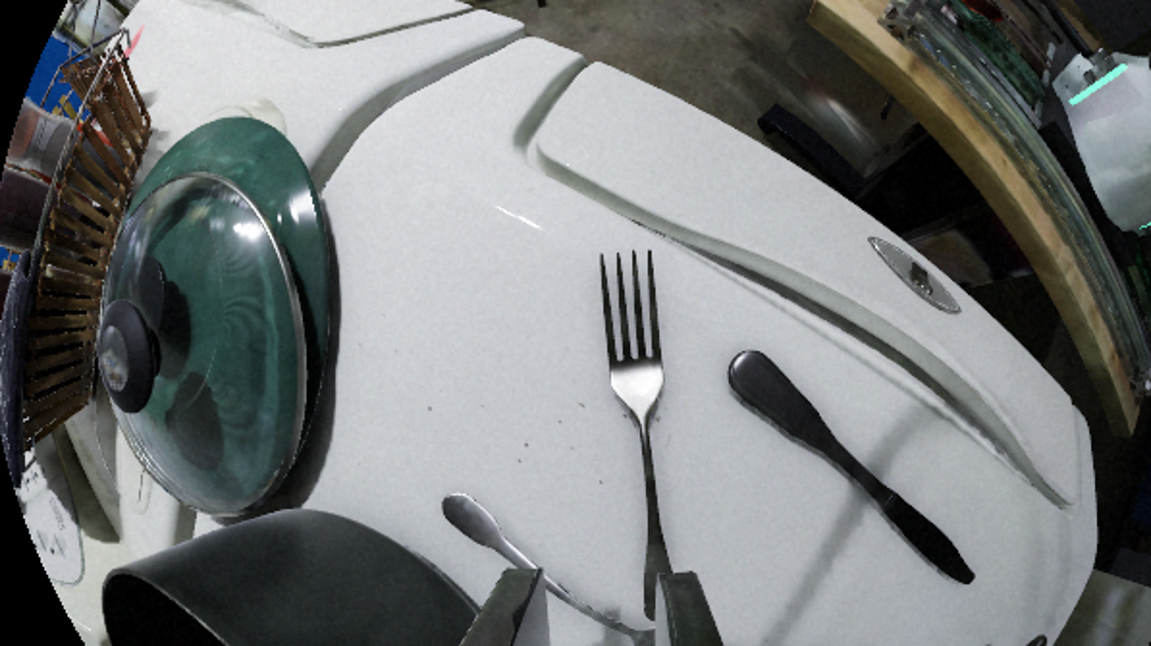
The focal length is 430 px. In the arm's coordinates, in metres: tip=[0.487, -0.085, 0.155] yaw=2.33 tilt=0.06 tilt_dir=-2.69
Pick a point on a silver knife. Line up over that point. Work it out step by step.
Silver knife: at (747, 375)
Going straight down, the gripper lands at: (604, 467)
Offset right in the picture ≈ 0.060 m
Offset up in the picture ≈ 0.040 m
Picture right, in the arm's axes = (cos(yaw), sin(yaw)) = (cos(2.33), sin(2.33)) = (-0.688, 0.725)
Picture up, in the arm's axes = (-sin(yaw), cos(yaw)) = (-0.725, -0.688)
Move = offset right × picture right + offset up × picture up = 0.060 × (-0.688, 0.725) + 0.040 × (-0.725, -0.688) = (-0.070, 0.016) m
New position = tip + move = (0.487, -0.085) + (-0.070, 0.016) = (0.417, -0.069) m
Distance to move = √((-0.070)² + 0.016²) = 0.072 m
Lined up before moving (within 0.02 m)? 0.072 ≥ 0.02, so no
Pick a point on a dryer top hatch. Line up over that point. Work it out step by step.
Dryer top hatch: at (870, 280)
Going straight down, the gripper lands at: (604, 467)
Offset right in the picture ≈ 0.160 m
Offset up in the picture ≈ 0.092 m
Picture right, in the arm's axes = (cos(yaw), sin(yaw)) = (cos(2.33), sin(2.33)) = (-0.688, 0.725)
Picture up, in the arm's axes = (-sin(yaw), cos(yaw)) = (-0.725, -0.688)
Move = offset right × picture right + offset up × picture up = 0.160 × (-0.688, 0.725) + 0.092 × (-0.725, -0.688) = (-0.177, 0.053) m
New position = tip + move = (0.487, -0.085) + (-0.177, 0.053) = (0.310, -0.032) m
Distance to move = √((-0.177)² + 0.053²) = 0.185 m
Lined up before moving (within 0.02 m)? 0.185 ≥ 0.02, so no
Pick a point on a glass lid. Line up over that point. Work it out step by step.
Glass lid: at (207, 436)
Going straight down, the gripper lands at: (604, 467)
Offset right in the picture ≈ -0.192 m
Offset up in the picture ≈ 0.003 m
Picture right, in the arm's axes = (cos(yaw), sin(yaw)) = (cos(2.33), sin(2.33)) = (-0.688, 0.725)
Picture up, in the arm's axes = (-sin(yaw), cos(yaw)) = (-0.725, -0.688)
Move = offset right × picture right + offset up × picture up = -0.192 × (-0.688, 0.725) + 0.003 × (-0.725, -0.688) = (0.130, -0.141) m
New position = tip + move = (0.487, -0.085) + (0.130, -0.141) = (0.617, -0.226) m
Distance to move = √(0.130² + (-0.141)²) = 0.192 m
Lined up before moving (within 0.02 m)? 0.192 ≥ 0.02, so no
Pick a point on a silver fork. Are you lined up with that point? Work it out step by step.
Silver fork: at (627, 373)
Going straight down, the gripper lands at: (604, 467)
Offset right in the picture ≈ 0.010 m
Offset up in the picture ≈ 0.042 m
Picture right, in the arm's axes = (cos(yaw), sin(yaw)) = (cos(2.33), sin(2.33)) = (-0.688, 0.725)
Picture up, in the arm's axes = (-sin(yaw), cos(yaw)) = (-0.725, -0.688)
Move = offset right × picture right + offset up × picture up = 0.010 × (-0.688, 0.725) + 0.042 × (-0.725, -0.688) = (-0.037, -0.022) m
New position = tip + move = (0.487, -0.085) + (-0.037, -0.022) = (0.450, -0.107) m
Distance to move = √((-0.037)² + (-0.022)²) = 0.043 m
Lined up (within 0.02 m)? 0.043 ≥ 0.02, so no
